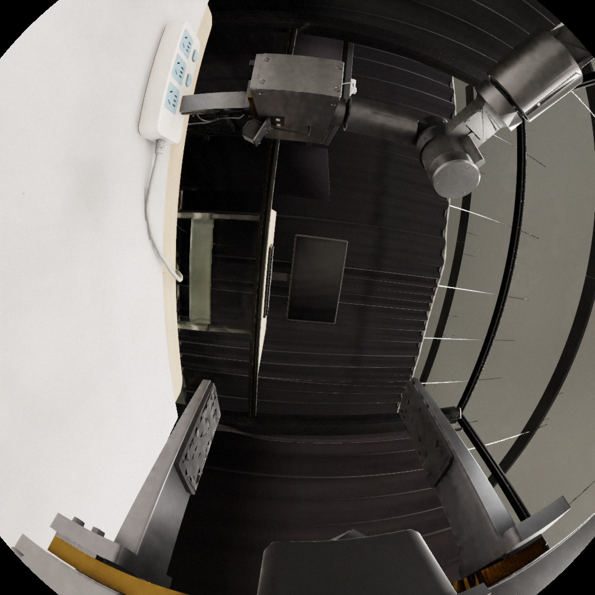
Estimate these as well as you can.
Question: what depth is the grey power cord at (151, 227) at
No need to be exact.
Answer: 0.29 m

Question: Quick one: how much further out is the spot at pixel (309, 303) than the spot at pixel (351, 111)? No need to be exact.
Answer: 1.41 m

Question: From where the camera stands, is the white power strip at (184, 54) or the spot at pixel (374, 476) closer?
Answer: the white power strip at (184, 54)

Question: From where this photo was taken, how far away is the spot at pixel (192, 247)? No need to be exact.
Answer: 1.49 m

